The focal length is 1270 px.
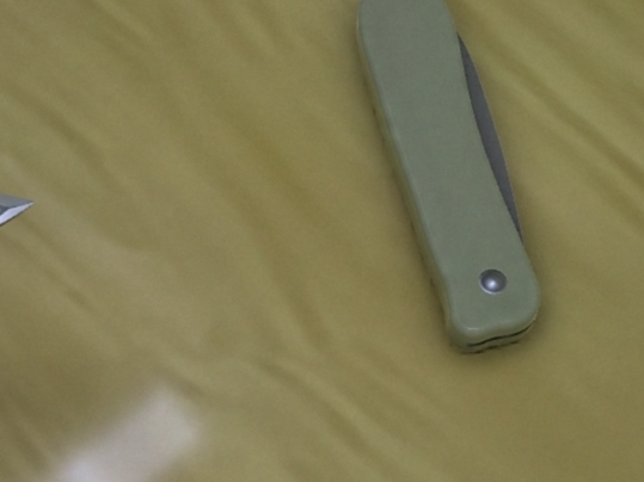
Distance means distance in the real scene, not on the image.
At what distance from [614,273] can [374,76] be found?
7.2cm

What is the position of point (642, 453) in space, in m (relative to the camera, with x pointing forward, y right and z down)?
(0.269, 0.065, 0.044)

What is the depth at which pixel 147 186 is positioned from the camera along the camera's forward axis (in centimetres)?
29.9

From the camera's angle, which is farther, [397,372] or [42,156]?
[42,156]

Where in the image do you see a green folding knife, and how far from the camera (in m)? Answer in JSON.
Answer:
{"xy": [465, 253], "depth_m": 0.280}

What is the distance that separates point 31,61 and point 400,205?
0.102 metres

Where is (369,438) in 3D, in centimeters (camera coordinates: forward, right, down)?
(26.9, 1.0, 4.1)

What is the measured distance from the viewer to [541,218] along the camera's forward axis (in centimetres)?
29.7

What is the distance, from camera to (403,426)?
0.889 feet

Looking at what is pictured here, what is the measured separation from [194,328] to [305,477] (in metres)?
0.042

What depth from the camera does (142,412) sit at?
0.889ft

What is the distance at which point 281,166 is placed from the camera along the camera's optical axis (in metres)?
0.303

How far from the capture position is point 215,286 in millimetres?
286

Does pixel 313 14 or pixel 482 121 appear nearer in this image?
pixel 482 121

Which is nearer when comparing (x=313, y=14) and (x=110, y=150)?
(x=110, y=150)

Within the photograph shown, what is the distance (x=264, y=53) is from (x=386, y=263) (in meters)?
0.067

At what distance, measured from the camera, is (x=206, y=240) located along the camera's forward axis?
0.959 ft

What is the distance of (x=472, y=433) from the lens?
271mm
